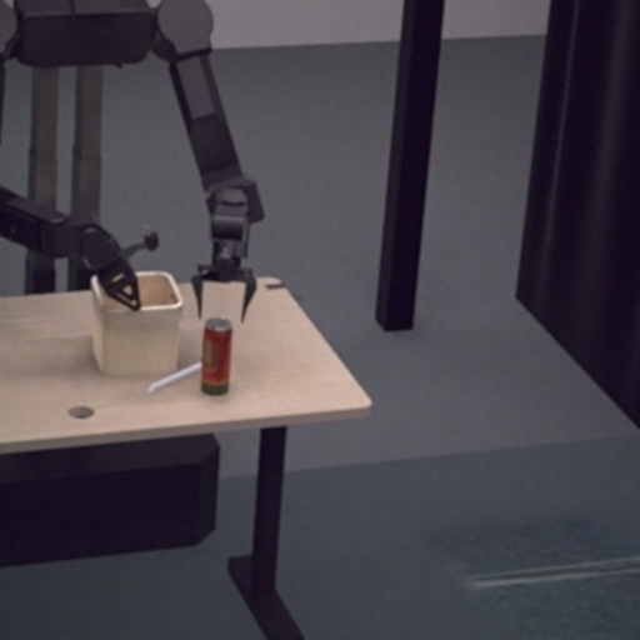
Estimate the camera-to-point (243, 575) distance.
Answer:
507 cm
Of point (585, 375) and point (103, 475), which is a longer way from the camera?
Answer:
point (585, 375)
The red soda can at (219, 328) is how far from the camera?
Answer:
448 cm
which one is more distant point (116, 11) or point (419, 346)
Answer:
point (419, 346)
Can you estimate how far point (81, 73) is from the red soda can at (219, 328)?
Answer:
76 cm
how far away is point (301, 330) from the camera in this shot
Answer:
482 cm
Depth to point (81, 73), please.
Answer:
493 cm
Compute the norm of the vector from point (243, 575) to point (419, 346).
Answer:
132 cm
